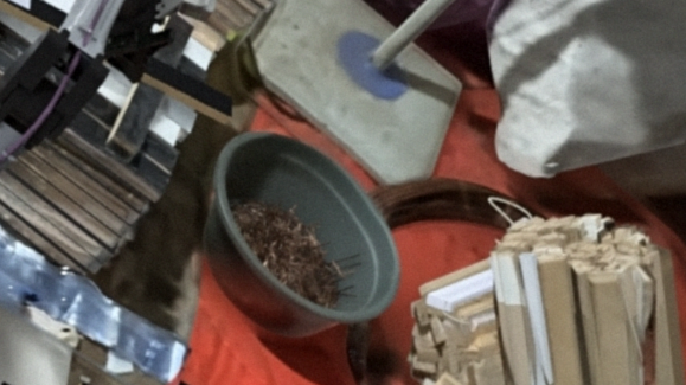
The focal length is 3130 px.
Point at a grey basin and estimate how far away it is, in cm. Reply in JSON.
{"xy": [305, 178], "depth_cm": 449.7}
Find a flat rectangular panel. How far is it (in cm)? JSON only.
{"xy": [372, 98], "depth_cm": 476.1}
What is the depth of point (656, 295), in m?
4.320
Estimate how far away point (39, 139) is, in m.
3.765
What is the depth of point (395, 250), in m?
4.460
